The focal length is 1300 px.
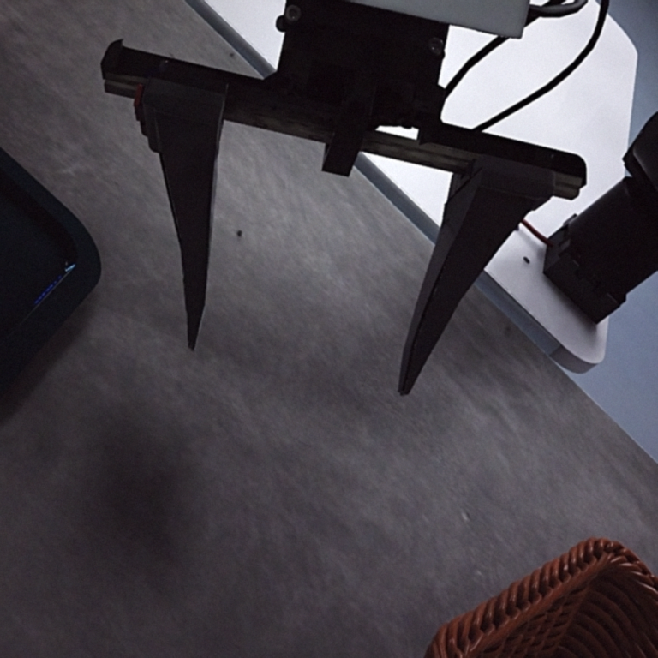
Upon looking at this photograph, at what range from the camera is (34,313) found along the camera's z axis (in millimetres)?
473

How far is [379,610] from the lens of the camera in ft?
1.719

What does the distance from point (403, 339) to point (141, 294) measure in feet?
0.590

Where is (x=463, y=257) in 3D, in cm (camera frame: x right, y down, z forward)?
(4.6, -2.4, 44.5)

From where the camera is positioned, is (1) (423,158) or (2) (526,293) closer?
(1) (423,158)

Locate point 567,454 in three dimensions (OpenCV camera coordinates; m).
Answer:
(0.134, 0.070, 0.729)

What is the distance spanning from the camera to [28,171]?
0.540 m

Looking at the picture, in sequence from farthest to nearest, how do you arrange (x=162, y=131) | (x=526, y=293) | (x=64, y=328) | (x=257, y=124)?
(x=526, y=293) > (x=64, y=328) > (x=257, y=124) > (x=162, y=131)

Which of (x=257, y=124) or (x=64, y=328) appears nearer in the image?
(x=257, y=124)

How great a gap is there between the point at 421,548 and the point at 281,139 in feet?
0.854

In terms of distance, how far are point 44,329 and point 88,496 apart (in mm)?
65

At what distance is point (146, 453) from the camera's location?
48.4cm

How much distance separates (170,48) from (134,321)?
22.4cm

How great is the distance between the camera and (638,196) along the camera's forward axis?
0.836m

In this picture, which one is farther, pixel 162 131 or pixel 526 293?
pixel 526 293

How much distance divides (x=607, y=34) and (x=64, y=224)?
37.98 inches

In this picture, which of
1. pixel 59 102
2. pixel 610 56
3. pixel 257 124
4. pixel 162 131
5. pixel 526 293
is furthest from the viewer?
pixel 610 56

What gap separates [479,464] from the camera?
0.652 metres

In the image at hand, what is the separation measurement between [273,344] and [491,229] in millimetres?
172

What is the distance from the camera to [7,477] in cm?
42.9

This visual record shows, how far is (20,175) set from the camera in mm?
518

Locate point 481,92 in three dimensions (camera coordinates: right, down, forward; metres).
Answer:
(0.115, -0.178, 0.982)

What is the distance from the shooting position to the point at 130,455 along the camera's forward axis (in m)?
0.477
